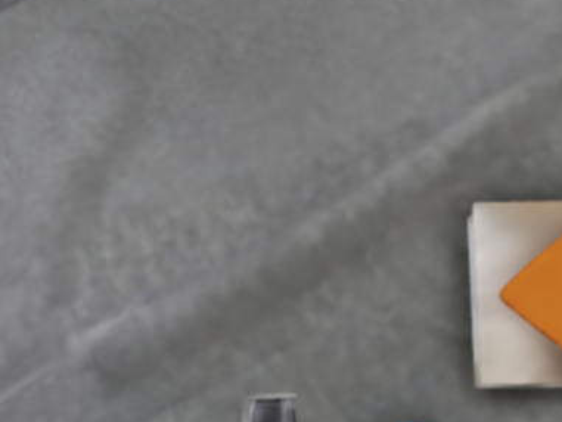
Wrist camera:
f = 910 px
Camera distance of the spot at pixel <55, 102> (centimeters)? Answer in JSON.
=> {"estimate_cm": 29.2}
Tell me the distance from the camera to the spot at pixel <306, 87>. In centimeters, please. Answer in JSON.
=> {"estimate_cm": 28.8}
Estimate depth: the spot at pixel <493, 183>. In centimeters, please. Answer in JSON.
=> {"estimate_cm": 27.2}
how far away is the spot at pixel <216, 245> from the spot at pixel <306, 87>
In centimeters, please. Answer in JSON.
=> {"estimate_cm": 5.8}
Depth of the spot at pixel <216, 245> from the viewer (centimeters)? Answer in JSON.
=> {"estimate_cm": 27.7}
